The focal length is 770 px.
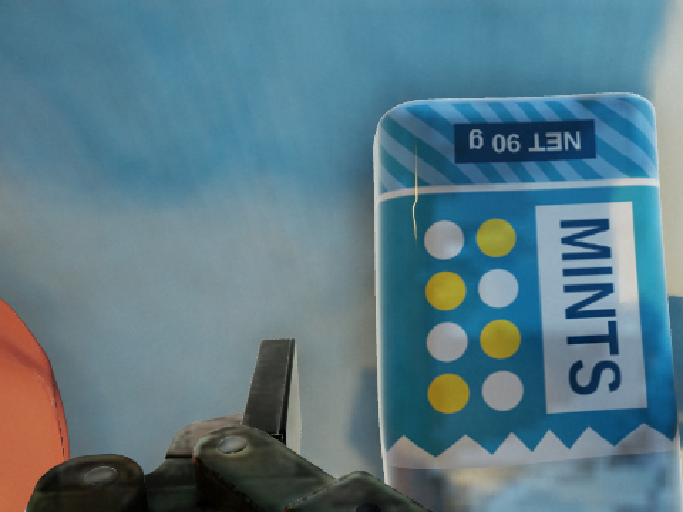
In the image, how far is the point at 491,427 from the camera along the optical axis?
14.9cm

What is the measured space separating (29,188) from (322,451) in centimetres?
9.8

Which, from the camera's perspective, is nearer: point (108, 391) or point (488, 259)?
point (488, 259)

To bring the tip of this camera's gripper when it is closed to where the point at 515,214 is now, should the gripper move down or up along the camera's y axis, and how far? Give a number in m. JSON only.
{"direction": "up", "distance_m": 0.029}

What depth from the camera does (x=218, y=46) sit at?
0.650ft

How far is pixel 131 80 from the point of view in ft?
0.648

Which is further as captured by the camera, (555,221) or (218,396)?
(218,396)

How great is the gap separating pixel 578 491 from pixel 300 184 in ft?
0.316

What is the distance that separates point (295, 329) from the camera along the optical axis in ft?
0.627

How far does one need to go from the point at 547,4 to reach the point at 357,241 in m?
0.078

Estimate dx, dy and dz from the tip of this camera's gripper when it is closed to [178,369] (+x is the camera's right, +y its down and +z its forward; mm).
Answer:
(-73, 7, 19)

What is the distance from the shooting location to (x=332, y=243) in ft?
0.633

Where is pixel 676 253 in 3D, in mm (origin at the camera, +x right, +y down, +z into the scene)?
(84, -1, 191)

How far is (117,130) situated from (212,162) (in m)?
0.026

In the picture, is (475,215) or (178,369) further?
(178,369)

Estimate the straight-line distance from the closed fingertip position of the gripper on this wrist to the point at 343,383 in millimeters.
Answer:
39

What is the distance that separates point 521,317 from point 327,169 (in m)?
0.067

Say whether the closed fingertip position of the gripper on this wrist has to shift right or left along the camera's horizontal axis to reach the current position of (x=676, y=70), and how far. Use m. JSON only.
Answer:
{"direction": "right", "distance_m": 0.052}

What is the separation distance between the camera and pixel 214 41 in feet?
0.650

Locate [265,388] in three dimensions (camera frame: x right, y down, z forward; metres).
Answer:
(-0.013, 0.023, 0.135)

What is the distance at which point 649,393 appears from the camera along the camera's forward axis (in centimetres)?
14.9

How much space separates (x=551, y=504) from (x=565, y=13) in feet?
0.399

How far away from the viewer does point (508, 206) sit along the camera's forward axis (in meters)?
0.153

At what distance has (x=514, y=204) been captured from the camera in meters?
0.153

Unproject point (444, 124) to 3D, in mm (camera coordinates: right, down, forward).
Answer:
(21, -26, 155)
